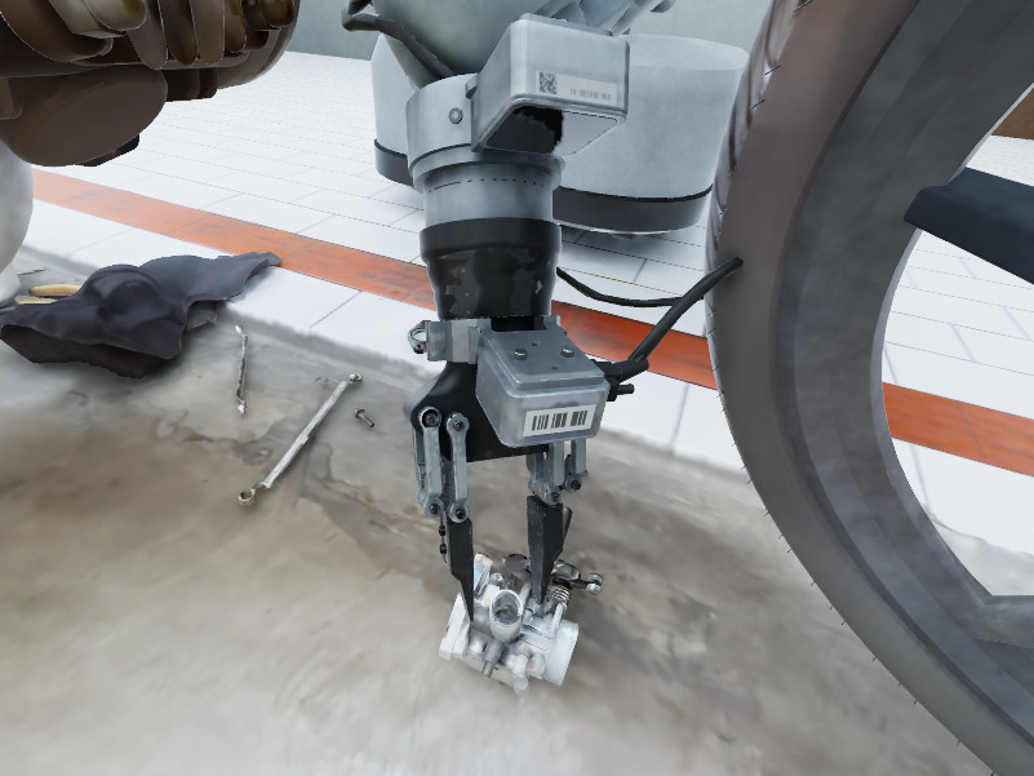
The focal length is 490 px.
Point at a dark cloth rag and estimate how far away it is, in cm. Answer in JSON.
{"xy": [150, 322], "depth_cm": 54.1}
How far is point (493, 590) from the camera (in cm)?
29.1
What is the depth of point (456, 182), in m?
0.210
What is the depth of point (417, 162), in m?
0.220
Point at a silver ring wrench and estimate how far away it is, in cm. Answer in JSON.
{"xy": [262, 486], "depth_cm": 42.3}
